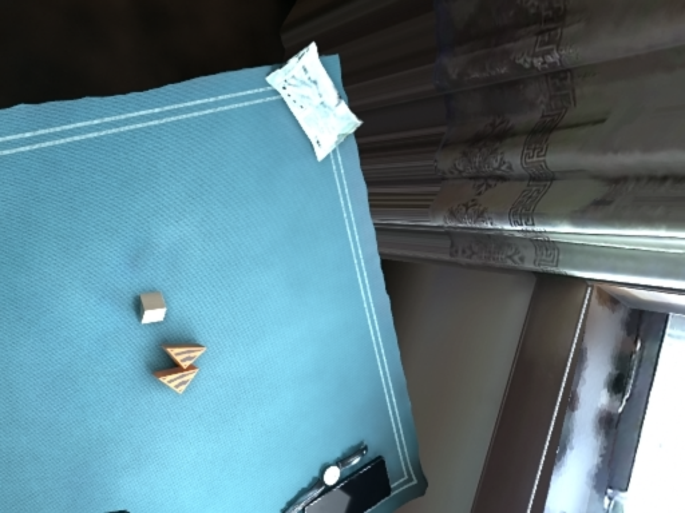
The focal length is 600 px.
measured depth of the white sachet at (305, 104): 90.8 cm
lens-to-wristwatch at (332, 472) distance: 99.4 cm
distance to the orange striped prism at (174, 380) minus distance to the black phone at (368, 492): -23.5 cm
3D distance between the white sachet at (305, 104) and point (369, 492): 66.3 cm
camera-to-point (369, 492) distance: 104.2 cm
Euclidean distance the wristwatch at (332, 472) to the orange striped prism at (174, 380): 34.0 cm
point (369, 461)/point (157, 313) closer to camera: point (157, 313)
